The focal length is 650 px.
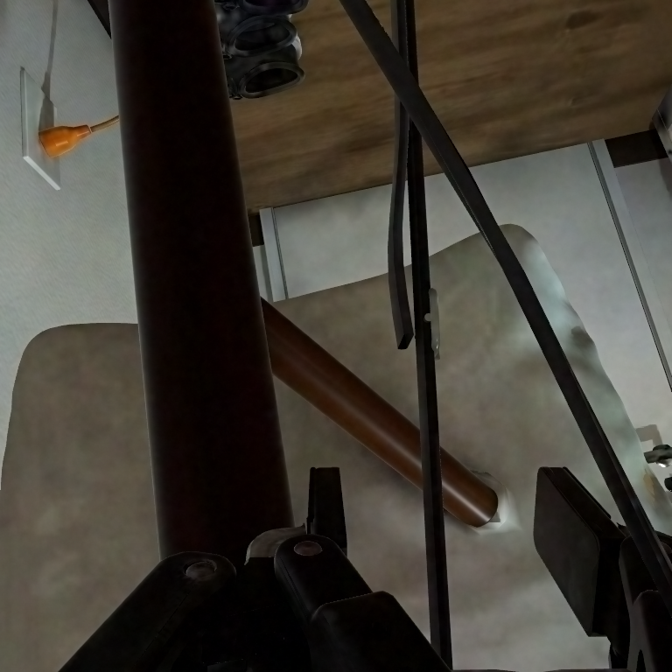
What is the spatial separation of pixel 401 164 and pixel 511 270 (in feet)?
0.414

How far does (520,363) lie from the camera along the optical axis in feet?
1.000

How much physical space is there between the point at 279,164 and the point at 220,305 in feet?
5.119

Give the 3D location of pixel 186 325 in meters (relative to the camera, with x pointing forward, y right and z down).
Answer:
(0.189, -0.043, -0.003)

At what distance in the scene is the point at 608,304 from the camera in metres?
1.717

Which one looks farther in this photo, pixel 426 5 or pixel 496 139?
pixel 496 139

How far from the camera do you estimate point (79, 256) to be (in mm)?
781

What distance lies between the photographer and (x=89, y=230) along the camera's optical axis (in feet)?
2.720

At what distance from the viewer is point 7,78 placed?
2.275 feet

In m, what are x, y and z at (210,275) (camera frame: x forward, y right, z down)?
(0.195, -0.038, -0.018)

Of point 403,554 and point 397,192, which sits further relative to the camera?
point 403,554

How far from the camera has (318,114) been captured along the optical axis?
1.522 meters

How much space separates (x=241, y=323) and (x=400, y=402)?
0.114 m

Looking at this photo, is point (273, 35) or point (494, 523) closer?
point (494, 523)

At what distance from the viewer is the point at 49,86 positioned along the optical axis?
796mm

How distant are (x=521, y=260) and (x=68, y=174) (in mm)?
652

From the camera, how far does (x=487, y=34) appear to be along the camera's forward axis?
1372mm
